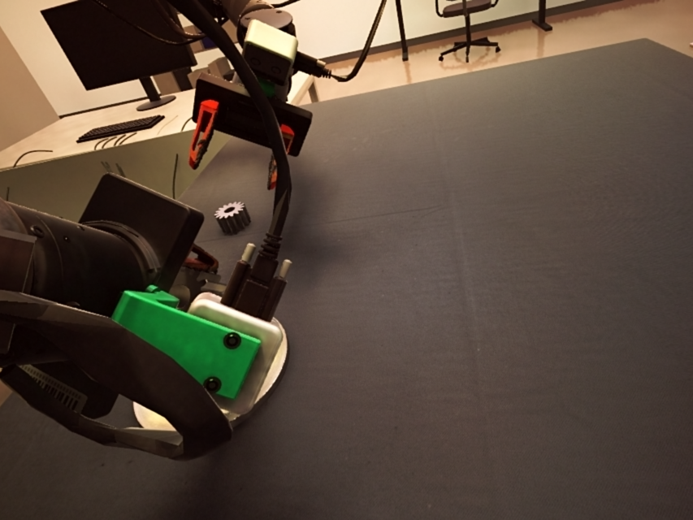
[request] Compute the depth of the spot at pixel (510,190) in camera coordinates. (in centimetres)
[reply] 49.9 cm
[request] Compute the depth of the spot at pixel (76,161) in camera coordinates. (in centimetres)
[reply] 143.7 cm
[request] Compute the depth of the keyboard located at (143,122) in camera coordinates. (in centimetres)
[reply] 179.7 cm
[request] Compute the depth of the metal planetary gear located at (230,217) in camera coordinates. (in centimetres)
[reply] 56.6 cm
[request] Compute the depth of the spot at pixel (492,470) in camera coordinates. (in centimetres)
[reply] 25.4 cm
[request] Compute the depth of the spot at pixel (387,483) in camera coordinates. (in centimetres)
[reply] 26.4 cm
